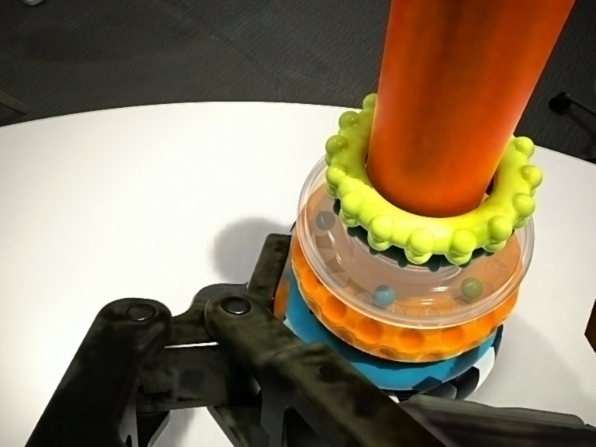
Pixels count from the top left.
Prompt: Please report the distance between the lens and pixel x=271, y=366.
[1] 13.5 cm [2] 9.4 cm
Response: 2

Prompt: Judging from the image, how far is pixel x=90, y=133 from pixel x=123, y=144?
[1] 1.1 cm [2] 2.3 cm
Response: 2

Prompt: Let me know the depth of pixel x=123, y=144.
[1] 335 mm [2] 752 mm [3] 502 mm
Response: 1

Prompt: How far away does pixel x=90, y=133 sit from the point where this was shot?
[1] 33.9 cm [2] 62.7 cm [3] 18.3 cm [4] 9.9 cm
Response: 1

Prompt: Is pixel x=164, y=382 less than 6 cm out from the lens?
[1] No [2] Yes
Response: 1

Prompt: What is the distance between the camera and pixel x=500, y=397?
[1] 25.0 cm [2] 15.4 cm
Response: 1

